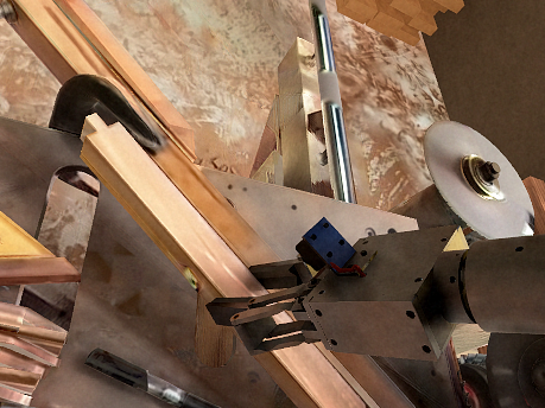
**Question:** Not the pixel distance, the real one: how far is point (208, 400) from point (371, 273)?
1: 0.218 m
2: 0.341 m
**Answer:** 1

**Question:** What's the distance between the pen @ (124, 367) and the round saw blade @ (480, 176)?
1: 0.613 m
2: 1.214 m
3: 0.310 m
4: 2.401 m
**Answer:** 1

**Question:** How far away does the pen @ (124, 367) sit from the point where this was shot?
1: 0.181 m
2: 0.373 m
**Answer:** 2

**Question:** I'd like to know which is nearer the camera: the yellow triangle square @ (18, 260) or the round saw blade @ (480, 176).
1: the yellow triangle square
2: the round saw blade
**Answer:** 1

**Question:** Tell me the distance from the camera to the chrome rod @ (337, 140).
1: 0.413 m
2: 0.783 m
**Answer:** 2

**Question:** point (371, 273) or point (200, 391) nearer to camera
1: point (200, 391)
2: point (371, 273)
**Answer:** 2

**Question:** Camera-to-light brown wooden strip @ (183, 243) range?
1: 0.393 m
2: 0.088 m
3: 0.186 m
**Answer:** 1

